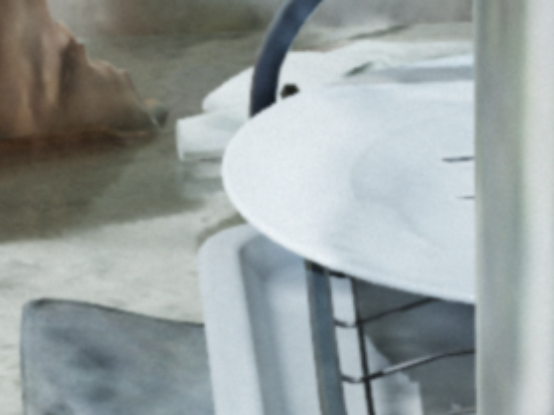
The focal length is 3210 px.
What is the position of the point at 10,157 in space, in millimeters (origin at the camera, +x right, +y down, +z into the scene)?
(-107, -20, 1289)

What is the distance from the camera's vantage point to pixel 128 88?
51.95 inches

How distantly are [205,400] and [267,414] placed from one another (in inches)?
5.08

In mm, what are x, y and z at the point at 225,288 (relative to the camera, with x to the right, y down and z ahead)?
(-16, 26, 1006)

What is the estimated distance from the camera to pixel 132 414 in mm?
1036

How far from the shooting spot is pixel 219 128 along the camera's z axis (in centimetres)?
127.6

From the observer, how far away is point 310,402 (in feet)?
3.127

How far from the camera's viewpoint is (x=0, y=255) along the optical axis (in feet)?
3.887

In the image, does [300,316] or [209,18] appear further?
[209,18]

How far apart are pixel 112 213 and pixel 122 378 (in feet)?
0.582

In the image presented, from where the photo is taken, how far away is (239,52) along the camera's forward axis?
4.653ft

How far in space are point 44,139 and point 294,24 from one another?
28.3cm

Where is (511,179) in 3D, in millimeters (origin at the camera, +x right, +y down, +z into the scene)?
(49, -6, 670)

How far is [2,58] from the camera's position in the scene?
4.195 ft

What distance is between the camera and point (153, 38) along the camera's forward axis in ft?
4.727

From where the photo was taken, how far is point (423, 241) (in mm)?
956

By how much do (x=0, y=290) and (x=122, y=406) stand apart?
125 millimetres

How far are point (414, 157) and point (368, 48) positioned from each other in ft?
1.095

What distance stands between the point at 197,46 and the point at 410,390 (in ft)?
1.609
